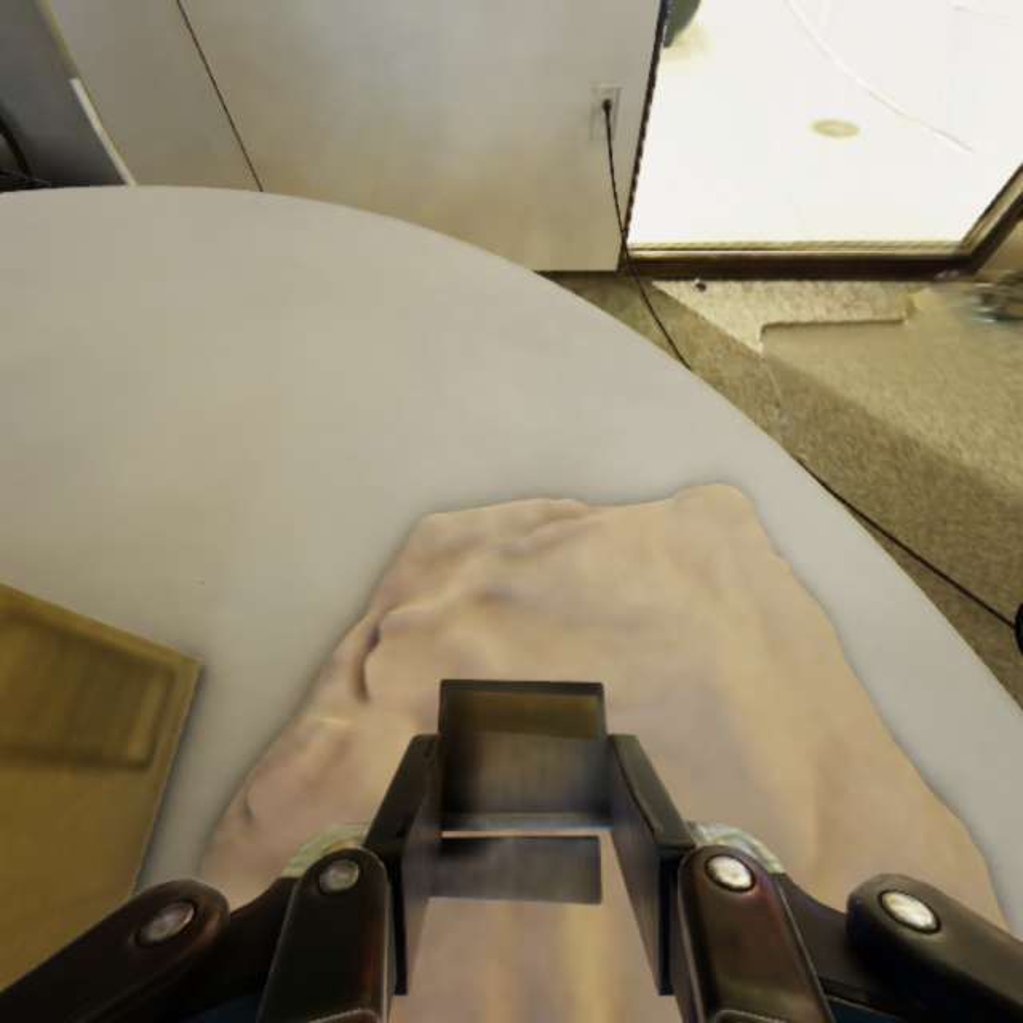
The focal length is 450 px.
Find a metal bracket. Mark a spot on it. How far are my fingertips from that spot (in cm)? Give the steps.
Where the fingertips would meet: at (523, 772), depth ≈ 10.4 cm
Metal bracket: at (512, 740), depth ≈ 10.6 cm
Forward = object depth − fingertip depth = 10.6 − 10.4 = 0.2 cm
Right of the fingertips ≈ -0.3 cm
Down from the fingertips ≈ -0.6 cm
Total distance = √(forward² + right² + down²) = √(0.2² + (-0.3)² + (-0.6)²) = 0.7 cm
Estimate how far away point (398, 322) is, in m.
0.339
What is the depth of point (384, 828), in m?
0.070
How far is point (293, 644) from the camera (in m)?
0.210
